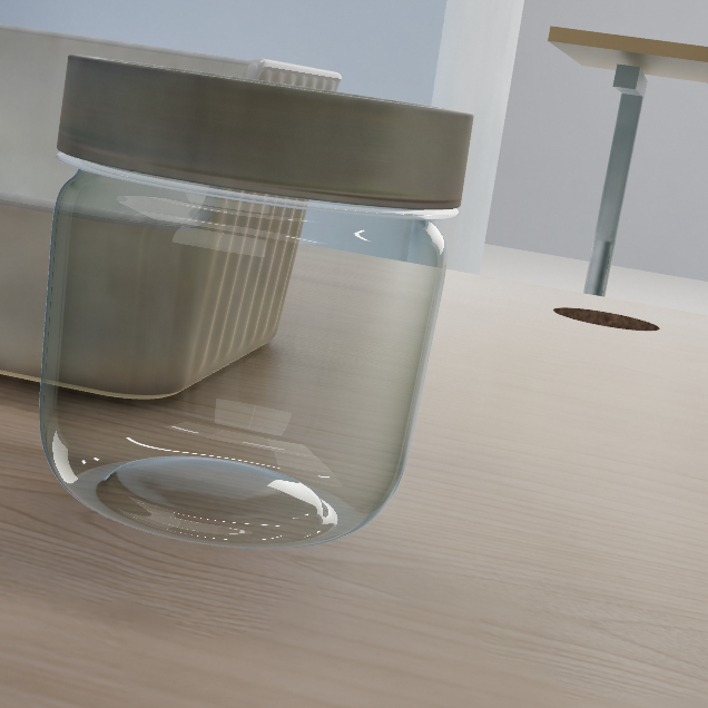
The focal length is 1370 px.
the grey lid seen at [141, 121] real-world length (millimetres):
75
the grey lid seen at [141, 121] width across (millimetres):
18
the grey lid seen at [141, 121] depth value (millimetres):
236
